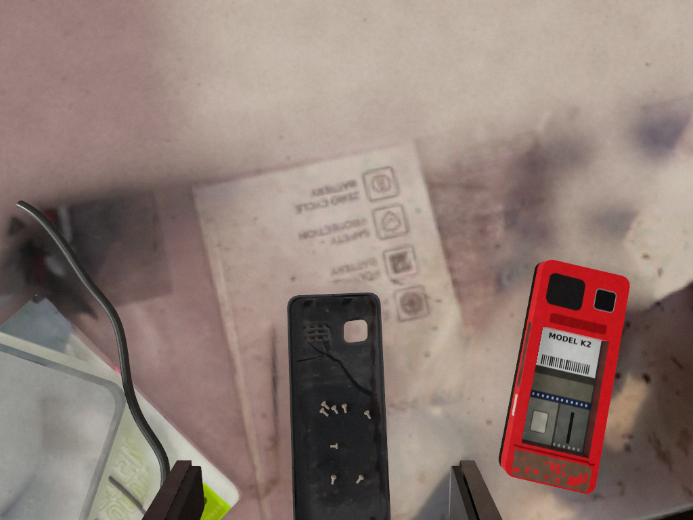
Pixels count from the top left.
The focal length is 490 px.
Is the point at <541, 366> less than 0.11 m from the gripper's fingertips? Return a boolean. false
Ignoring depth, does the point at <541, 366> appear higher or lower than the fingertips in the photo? higher
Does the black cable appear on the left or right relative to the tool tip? left
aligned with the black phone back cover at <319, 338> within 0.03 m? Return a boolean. true
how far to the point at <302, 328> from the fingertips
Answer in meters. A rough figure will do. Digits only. 0.13
